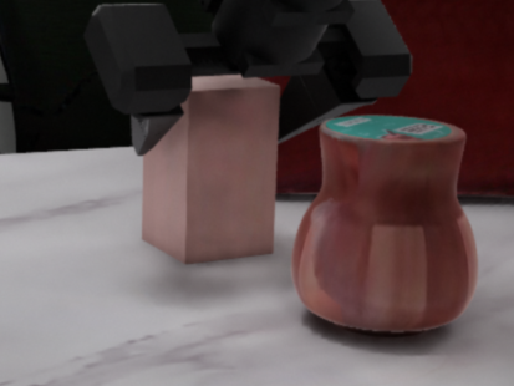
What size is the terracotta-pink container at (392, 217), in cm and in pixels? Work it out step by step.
Real span ≈ 11.4 cm
Edge pixels: (384, 116), (384, 337)
Span in the image = 337 − 116 = 221 px
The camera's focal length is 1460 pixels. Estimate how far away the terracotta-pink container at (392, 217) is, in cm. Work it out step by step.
Distance = focal length × real span / span in the image = 1460 × 11.4 / 221 = 75.3 cm
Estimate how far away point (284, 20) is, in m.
0.755
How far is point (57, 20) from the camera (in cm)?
169.3
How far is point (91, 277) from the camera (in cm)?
81.6
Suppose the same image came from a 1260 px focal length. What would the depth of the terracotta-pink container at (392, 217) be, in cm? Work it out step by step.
Distance = focal length × real span / span in the image = 1260 × 11.4 / 221 = 65.0 cm
